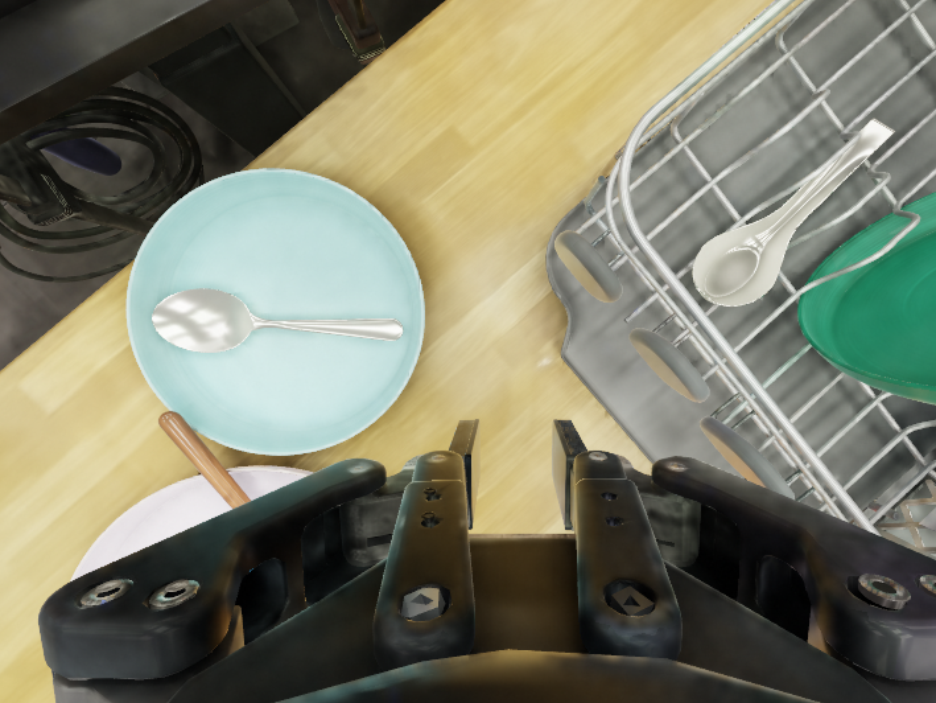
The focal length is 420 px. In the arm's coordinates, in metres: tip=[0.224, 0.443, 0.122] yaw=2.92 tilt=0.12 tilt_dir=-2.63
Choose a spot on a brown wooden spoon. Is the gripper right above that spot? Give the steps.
Brown wooden spoon: at (215, 472)
Where the gripper would land: (494, 385)
Offset right in the picture ~ -0.178 m
Offset up in the picture ~ -0.048 m
Picture right, in the arm's axes = (cos(yaw), sin(yaw)) = (cos(2.92), sin(2.92)) = (-0.976, 0.220)
Picture up, in the arm's axes = (-sin(yaw), cos(yaw)) = (-0.220, -0.976)
Move = offset right * picture right + offset up * picture up = -0.178 * (-0.976, 0.220) + (-0.048) * (-0.220, -0.976) = (0.184, 0.008) m
Target = tip + move = (0.224, 0.443) + (0.184, 0.008) = (0.408, 0.451) m
Length of the move = sqrt(0.184**2 + 0.008**2) = 0.184 m
Lined up (within 0.02 m)? 0.184 >= 0.02, so no
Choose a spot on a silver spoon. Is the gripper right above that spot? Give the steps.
Silver spoon: at (225, 327)
Where the gripper would land: (494, 385)
Offset right in the picture ~ -0.185 m
Offset up in the picture ~ 0.042 m
Picture right, in the arm's axes = (cos(yaw), sin(yaw)) = (cos(2.92), sin(2.92)) = (-0.976, 0.220)
Picture up, in the arm's axes = (-sin(yaw), cos(yaw)) = (-0.220, -0.976)
Move = offset right * picture right + offset up * picture up = -0.185 * (-0.976, 0.220) + 0.042 * (-0.220, -0.976) = (0.171, -0.082) m
Target = tip + move = (0.224, 0.443) + (0.171, -0.082) = (0.395, 0.361) m
Length of the move = sqrt(0.171**2 + (-0.082)**2) = 0.190 m
Lined up (within 0.02 m)? 0.190 >= 0.02, so no
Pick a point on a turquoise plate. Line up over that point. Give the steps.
Turquoise plate: at (206, 237)
Where the gripper would land: (494, 385)
Offset right in the picture ~ -0.196 m
Offset up in the picture ~ 0.104 m
Picture right, in the arm's axes = (cos(yaw), sin(yaw)) = (cos(2.92), sin(2.92)) = (-0.976, 0.220)
Picture up, in the arm's axes = (-sin(yaw), cos(yaw)) = (-0.220, -0.976)
Move = offset right * picture right + offset up * picture up = -0.196 * (-0.976, 0.220) + 0.104 * (-0.220, -0.976) = (0.168, -0.145) m
Target = tip + move = (0.224, 0.443) + (0.168, -0.145) = (0.392, 0.298) m
Length of the move = sqrt(0.168**2 + (-0.145)**2) = 0.222 m
Lined up before the move (within 0.02 m)? 0.222 >= 0.02, so no
